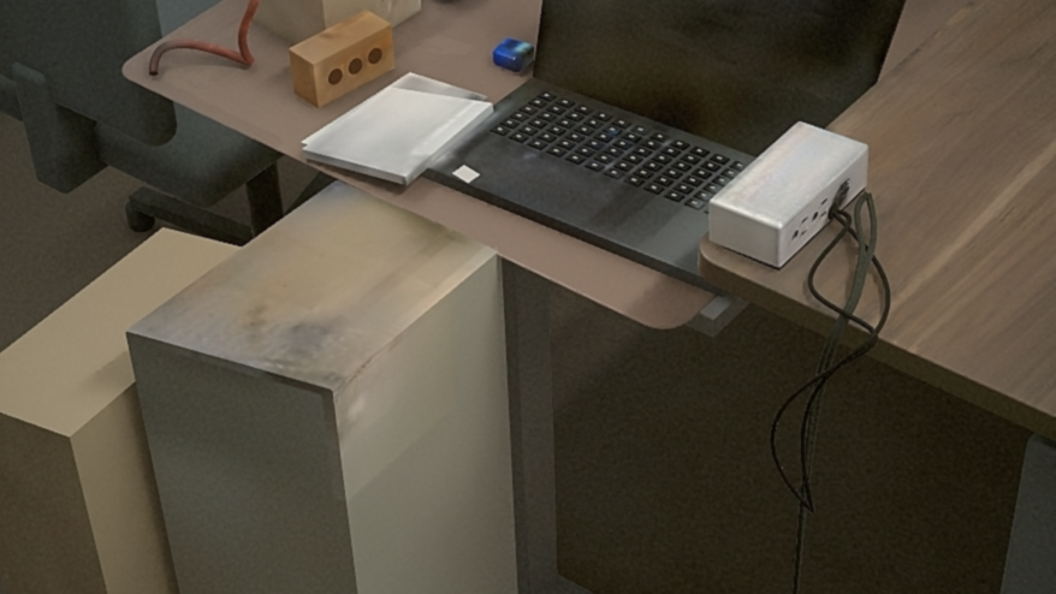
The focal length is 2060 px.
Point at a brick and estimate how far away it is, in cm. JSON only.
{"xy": [344, 55], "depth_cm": 210.9}
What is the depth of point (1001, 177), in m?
1.78
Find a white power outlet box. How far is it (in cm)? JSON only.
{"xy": [806, 186], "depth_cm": 170.4}
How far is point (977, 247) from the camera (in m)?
1.71
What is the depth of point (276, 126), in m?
2.10
